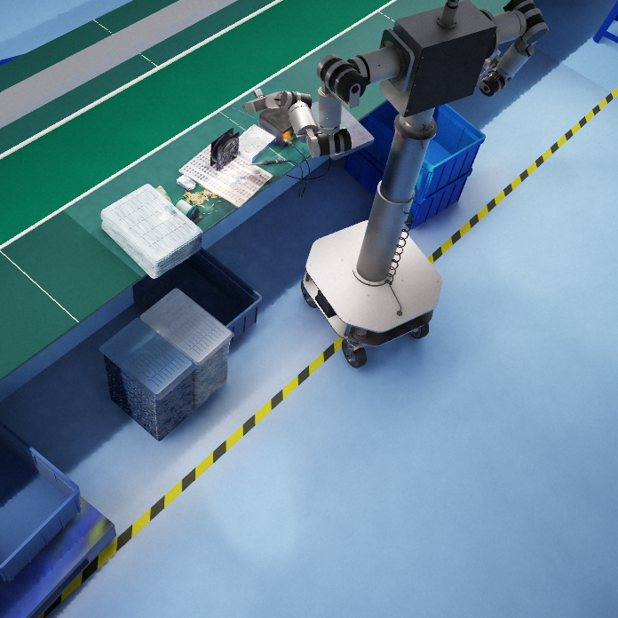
[INFO] the white tray at pixel (270,138) observed depth: 3.68 m
[INFO] estimated depth of the black fume fan at pixel (229,143): 3.45 m
[INFO] point (340,163)/the work board at pixel (252,182) closer to camera: The work board at pixel (252,182)
[INFO] point (467,321) vs point (55,183) closest: Point (55,183)
[INFO] estimated depth of point (459,312): 4.25 m
[INFO] point (280,345) camera depth: 4.00 m
[INFO] depth reading for point (304,66): 4.02 m
